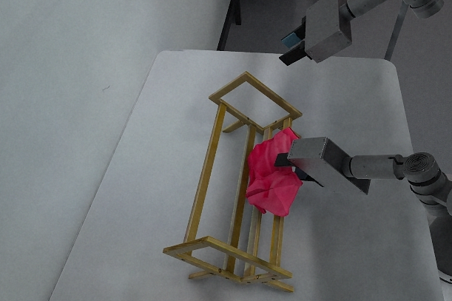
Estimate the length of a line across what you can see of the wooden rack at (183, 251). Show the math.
True size ≈ 43.8 cm
Edges: (227, 279), (254, 77)
Size in the image = √((254 - 227)² + (279 - 77)²) = 204 px
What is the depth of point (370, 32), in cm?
241.8
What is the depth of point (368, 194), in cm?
86.6
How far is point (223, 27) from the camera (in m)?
2.445
